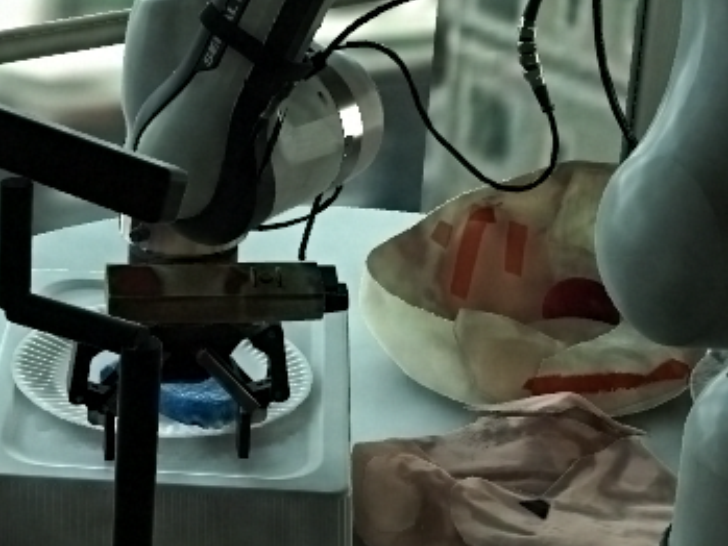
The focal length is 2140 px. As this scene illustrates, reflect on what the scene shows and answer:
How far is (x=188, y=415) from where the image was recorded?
60.82 inches

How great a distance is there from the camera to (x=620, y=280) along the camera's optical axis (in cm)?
102.3

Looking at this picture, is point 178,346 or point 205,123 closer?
point 205,123

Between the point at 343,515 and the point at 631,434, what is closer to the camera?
the point at 343,515

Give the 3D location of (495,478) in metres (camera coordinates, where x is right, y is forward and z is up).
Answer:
(0.108, 1.787, -0.169)

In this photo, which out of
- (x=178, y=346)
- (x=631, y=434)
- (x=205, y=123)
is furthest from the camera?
(x=631, y=434)

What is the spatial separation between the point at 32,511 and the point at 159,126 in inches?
13.51

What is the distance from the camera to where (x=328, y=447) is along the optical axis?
153.5 cm

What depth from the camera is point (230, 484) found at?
4.841ft

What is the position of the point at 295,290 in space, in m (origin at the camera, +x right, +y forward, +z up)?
(-0.044, 1.371, -0.011)

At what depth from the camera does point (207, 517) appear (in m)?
1.48

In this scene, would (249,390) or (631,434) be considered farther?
(631,434)

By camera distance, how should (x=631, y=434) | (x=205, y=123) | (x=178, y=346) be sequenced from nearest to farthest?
(x=205, y=123) < (x=178, y=346) < (x=631, y=434)

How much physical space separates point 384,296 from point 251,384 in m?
0.48

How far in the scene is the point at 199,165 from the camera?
1.25m

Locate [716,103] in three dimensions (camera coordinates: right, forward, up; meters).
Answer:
(0.166, 1.019, 0.080)

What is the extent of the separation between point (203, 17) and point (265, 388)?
343 millimetres

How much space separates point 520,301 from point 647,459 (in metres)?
0.34

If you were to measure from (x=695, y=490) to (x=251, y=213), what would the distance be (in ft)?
1.03

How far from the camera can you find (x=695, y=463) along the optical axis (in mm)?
1115

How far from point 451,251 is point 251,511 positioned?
66.2cm

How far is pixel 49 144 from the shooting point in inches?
42.69

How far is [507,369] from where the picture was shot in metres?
1.91
